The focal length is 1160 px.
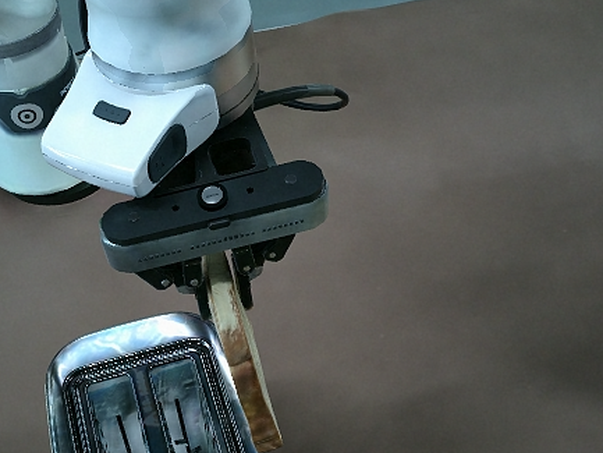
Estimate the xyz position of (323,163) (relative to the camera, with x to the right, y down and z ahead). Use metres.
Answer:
(0.026, -0.073, 1.353)

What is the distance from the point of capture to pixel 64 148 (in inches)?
23.36

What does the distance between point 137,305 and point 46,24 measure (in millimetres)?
308

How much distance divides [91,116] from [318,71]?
2.933 feet

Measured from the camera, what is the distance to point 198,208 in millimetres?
599

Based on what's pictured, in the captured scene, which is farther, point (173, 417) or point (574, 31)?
point (574, 31)

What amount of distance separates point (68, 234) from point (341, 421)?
40.1 centimetres

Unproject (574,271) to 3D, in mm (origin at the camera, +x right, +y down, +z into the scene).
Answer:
(286, 47, 1215)

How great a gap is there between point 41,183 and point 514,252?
0.534m

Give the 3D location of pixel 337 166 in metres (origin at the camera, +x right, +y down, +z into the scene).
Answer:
(0.042, -0.070, 1.348)

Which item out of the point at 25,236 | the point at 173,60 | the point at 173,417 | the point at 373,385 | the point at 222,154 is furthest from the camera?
the point at 25,236

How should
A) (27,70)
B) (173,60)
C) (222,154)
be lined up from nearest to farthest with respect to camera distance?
1. (173,60)
2. (222,154)
3. (27,70)

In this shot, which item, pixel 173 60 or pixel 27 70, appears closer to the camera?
pixel 173 60

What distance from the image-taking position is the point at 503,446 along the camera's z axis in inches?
42.24

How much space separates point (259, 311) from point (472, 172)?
1.013 ft

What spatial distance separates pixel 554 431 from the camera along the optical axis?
1081 mm

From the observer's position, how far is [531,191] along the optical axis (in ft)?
4.264

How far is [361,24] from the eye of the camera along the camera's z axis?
1.529 metres

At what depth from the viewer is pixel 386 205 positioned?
1.299 meters

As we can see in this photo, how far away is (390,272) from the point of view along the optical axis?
1.230 meters

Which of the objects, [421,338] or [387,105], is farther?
[387,105]

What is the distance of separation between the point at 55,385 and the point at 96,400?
3.9 centimetres

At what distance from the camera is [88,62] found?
0.617m
